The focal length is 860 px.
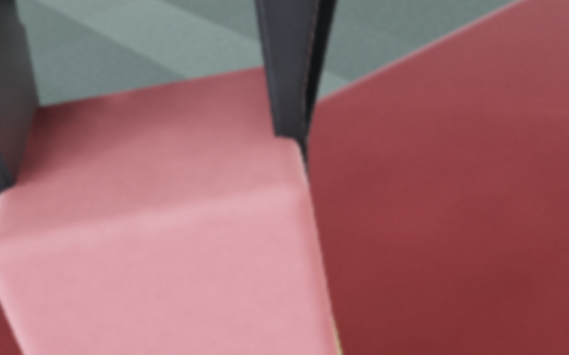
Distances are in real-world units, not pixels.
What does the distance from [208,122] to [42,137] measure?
0.038 m

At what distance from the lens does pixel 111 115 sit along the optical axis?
19.8 centimetres

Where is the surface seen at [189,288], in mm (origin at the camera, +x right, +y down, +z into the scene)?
(-18, 22, 169)

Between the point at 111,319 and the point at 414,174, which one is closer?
the point at 111,319

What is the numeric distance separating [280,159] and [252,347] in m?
0.040

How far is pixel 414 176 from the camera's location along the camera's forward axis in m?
0.398

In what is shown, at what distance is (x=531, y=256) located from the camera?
34.0cm

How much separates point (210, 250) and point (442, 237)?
0.210 m

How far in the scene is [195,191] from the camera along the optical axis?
0.164m

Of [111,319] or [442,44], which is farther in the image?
[442,44]

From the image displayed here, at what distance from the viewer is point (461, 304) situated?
32.3 cm

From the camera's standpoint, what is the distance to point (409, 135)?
0.428m

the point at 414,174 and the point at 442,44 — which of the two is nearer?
the point at 414,174

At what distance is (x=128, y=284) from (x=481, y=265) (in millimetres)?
205

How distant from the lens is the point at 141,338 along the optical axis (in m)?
0.174

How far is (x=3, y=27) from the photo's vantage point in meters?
0.198

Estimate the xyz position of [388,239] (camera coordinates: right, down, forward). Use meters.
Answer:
(0.044, 0.026, 0.362)
